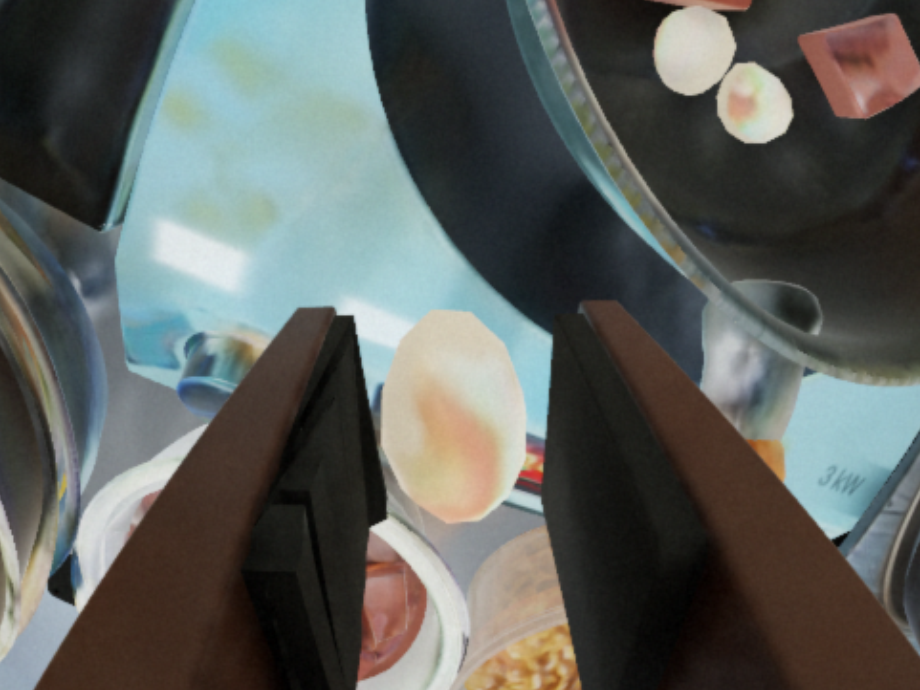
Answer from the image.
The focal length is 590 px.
How far to go forward till I'm level with the white tub near (431,664) (millimeters)?

96

is the point at (194,236) on the gripper's right side

Nope

Estimate the vertical offset, in the gripper frame, from the end-effector axis to the white tub near (431,664). Measure in millimeters.

down 189

